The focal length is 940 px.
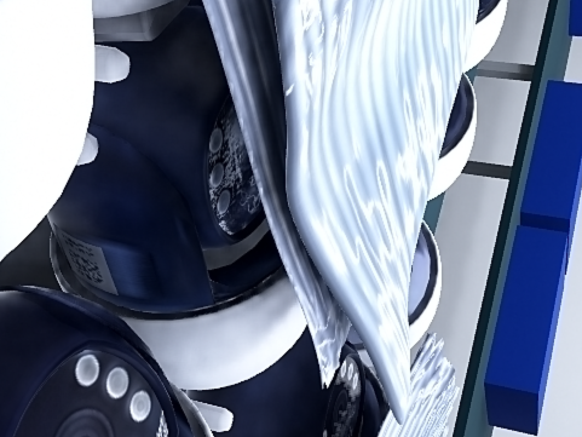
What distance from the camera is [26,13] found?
0.178m

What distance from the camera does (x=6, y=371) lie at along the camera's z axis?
0.852 ft

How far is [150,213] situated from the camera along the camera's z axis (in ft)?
1.052

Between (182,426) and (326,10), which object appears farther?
(182,426)

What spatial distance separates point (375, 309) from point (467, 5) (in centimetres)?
13.9

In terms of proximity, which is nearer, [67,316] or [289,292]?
[67,316]

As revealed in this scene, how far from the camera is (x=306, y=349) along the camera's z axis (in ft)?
1.570

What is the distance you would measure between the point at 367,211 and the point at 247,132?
6.4 centimetres

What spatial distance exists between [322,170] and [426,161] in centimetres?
10.1

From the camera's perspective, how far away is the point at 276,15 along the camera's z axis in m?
0.208

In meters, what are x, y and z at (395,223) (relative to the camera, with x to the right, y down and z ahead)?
(0.036, 0.002, 0.324)

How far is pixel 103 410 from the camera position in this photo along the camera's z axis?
0.917ft

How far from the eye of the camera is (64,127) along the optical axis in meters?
0.202

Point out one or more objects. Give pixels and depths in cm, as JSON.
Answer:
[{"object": "ribbed packaging bag", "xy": [386, 49], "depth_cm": 28.1}]

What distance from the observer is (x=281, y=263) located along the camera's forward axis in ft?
1.196

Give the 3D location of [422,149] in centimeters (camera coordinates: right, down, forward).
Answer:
(4.8, -2.5, 34.4)

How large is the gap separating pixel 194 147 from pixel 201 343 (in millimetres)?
85

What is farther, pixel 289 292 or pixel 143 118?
pixel 289 292
